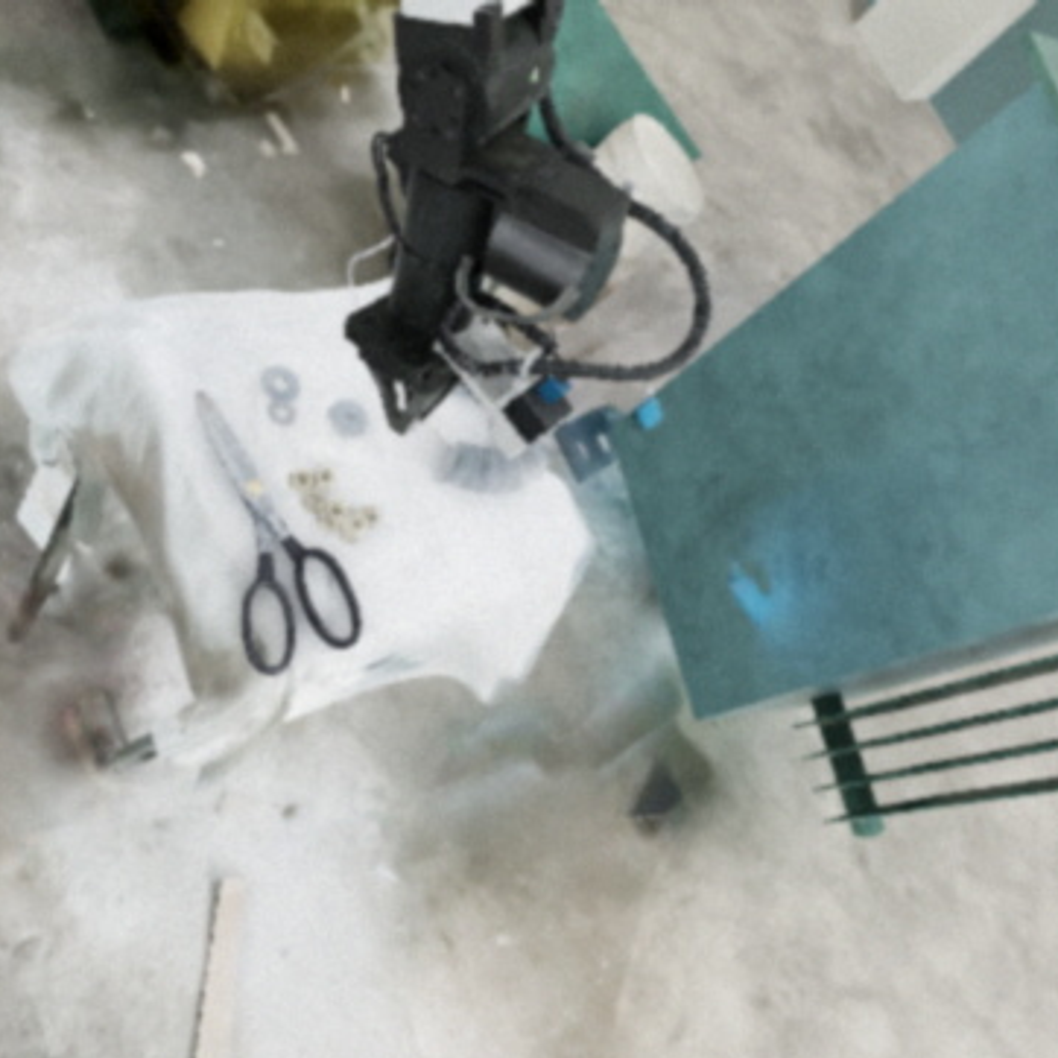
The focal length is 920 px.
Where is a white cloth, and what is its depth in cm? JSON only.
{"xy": [442, 615], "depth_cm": 75.4}
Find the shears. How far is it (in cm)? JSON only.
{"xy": [235, 463], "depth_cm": 69.2}
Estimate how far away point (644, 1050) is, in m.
1.477
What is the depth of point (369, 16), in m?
1.754
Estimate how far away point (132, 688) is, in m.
1.349
